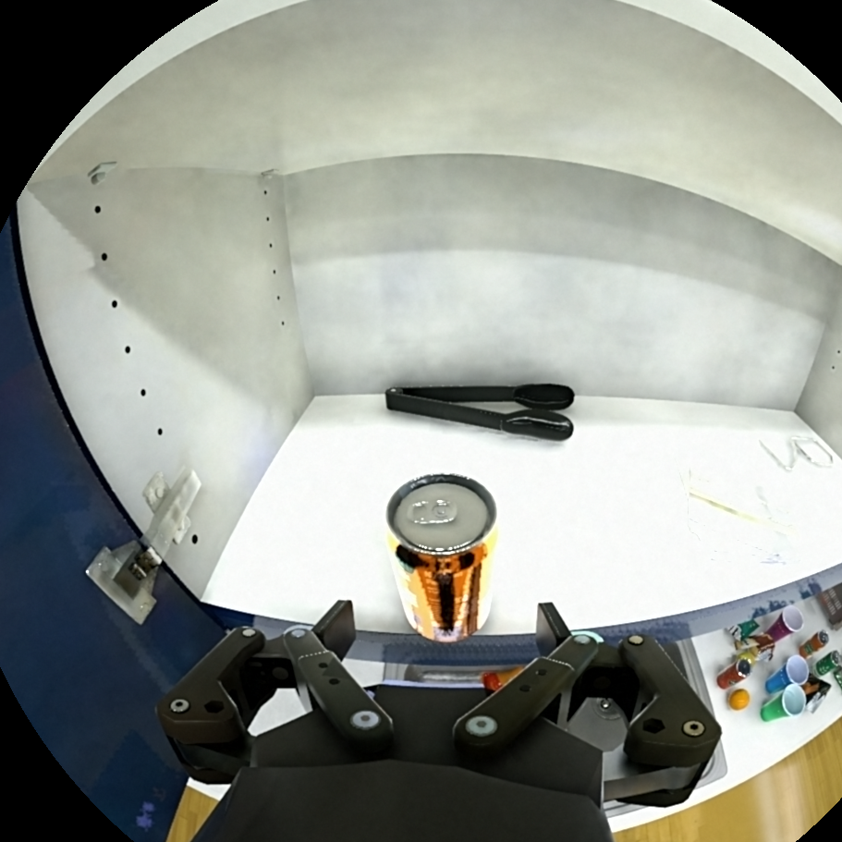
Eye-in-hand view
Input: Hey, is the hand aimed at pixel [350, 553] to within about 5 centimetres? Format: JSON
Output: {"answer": false}
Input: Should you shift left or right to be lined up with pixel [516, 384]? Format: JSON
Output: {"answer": "right"}
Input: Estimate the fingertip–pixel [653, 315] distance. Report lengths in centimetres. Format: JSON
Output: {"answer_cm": 44.3}
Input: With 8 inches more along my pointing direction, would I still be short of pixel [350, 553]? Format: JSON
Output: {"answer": false}
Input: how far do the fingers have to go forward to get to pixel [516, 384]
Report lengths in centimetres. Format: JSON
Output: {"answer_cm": 30.8}
